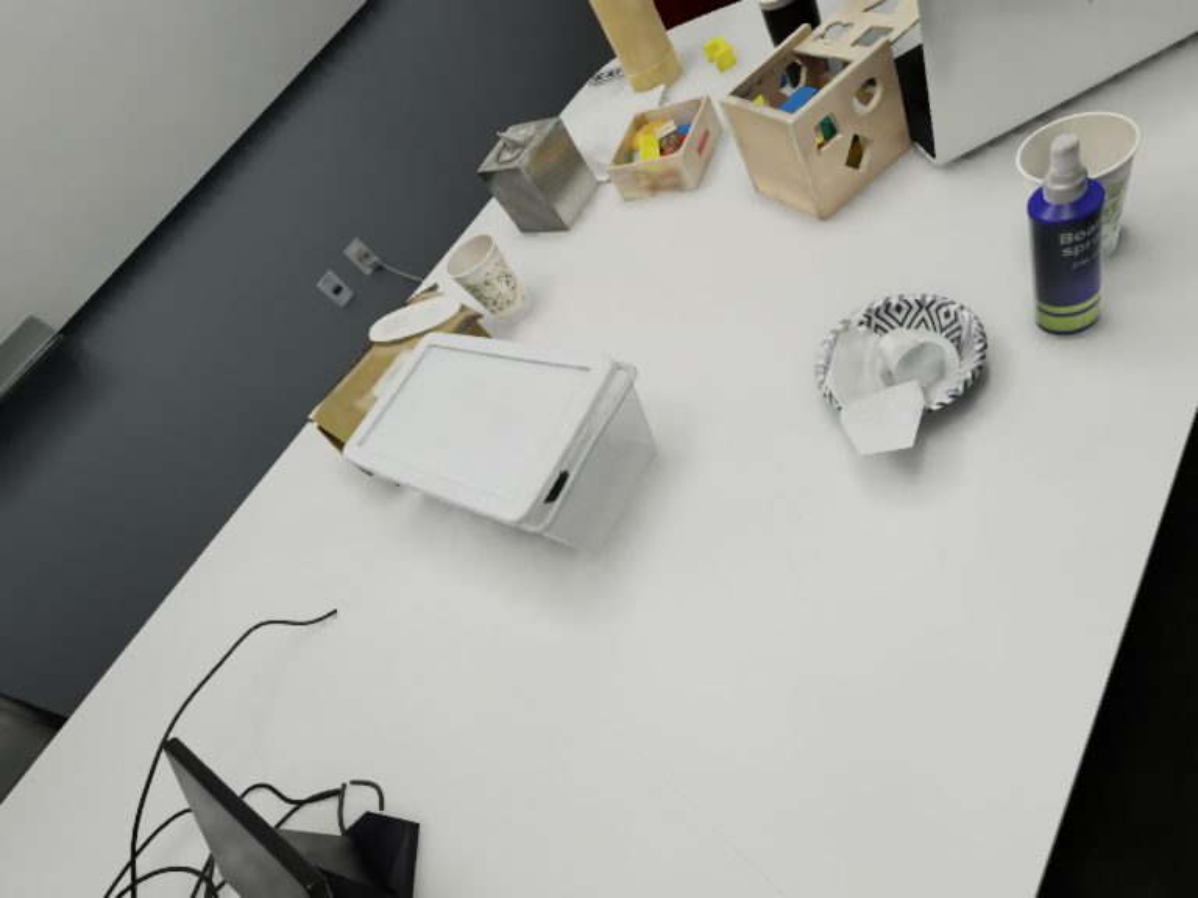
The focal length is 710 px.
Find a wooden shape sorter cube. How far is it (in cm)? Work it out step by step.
Location: (802, 178)
Edges: (786, 39), (893, 162)
Apparent size = sqrt((893 - 786)^2 + (162 - 39)^2) = 163 px
Real size: about 19.6 cm
Distance from the camera = focal length * real size / apparent size = 710 * 19.6 / 163 = 85.4 cm
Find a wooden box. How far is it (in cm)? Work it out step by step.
Location: (630, 183)
Edges: (606, 166), (720, 137)
Apparent size = sqrt((720 - 606)^2 + (166 - 137)^2) = 118 px
Real size: about 17.5 cm
Distance from the camera = focal length * real size / apparent size = 710 * 17.5 / 118 = 105.3 cm
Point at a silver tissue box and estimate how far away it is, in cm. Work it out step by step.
Location: (551, 198)
Edges: (502, 207), (578, 149)
Apparent size = sqrt((578 - 502)^2 + (207 - 149)^2) = 96 px
Real size: about 15.2 cm
Distance from the camera = focal length * real size / apparent size = 710 * 15.2 / 96 = 112.4 cm
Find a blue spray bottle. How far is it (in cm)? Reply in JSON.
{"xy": [1075, 228], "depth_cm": 53.8}
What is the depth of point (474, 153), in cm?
233.9
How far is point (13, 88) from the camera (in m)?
1.50
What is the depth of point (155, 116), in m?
1.69
